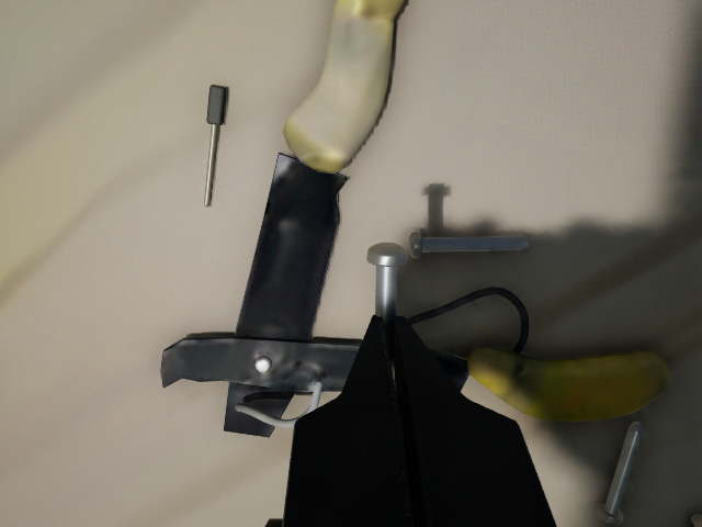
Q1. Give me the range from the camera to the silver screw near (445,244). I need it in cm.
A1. Around 13.7 cm.

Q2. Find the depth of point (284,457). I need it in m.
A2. Around 0.157 m.

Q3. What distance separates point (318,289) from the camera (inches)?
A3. Around 5.6 in.

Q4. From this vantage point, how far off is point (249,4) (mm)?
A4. Around 128 mm.

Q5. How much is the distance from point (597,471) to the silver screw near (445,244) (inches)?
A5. Around 3.4 in.

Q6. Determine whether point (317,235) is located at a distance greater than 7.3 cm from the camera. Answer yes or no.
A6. Yes.

